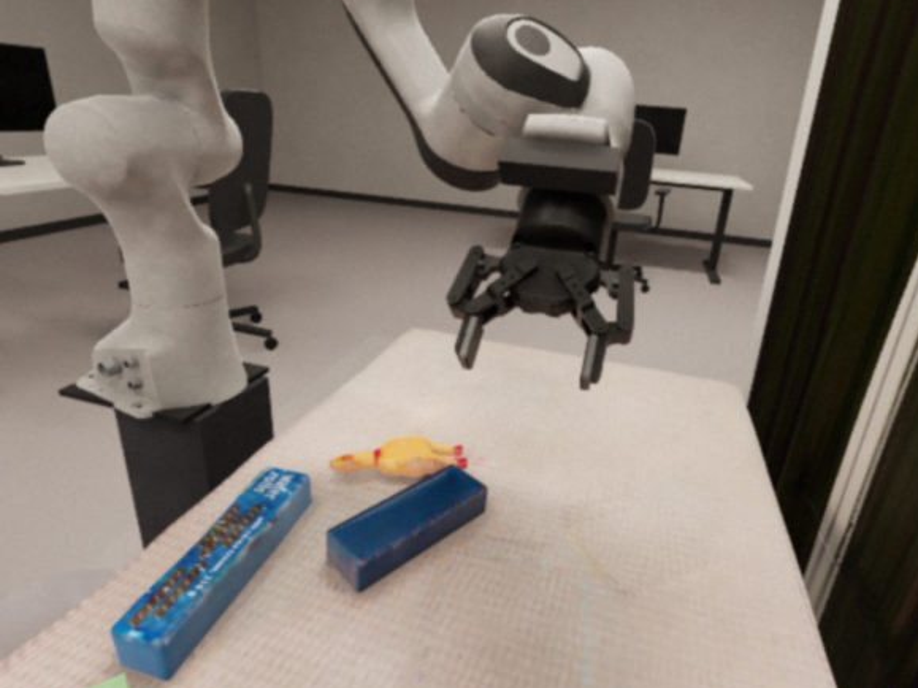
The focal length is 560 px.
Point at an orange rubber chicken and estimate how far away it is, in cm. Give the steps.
Position in the image: (409, 449)
Endpoints: (336, 456), (456, 456)
Size in pixels = 456 - 336 = 120 px
Physical size ≈ 13.5 cm
Distance from the camera = focal length · physical size / size in pixels = 560 · 13.5 / 120 = 63.0 cm
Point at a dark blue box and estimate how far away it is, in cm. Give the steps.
Position in the image: (414, 527)
Endpoints: (334, 568), (473, 477)
Size in pixels = √((473 - 334)² + (568 - 477)²) = 166 px
Physical size ≈ 16.1 cm
Distance from the camera = focal length · physical size / size in pixels = 560 · 16.1 / 166 = 54.3 cm
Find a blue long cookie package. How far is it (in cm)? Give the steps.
Position in the image: (222, 566)
Endpoints: (189, 550), (240, 591)
Size in pixels = √((240 - 189)² + (591 - 550)²) = 65 px
Physical size ≈ 5.5 cm
Distance from the camera = focal length · physical size / size in pixels = 560 · 5.5 / 65 = 47.4 cm
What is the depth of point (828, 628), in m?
1.109
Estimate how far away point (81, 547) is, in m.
1.441
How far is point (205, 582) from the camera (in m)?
0.447
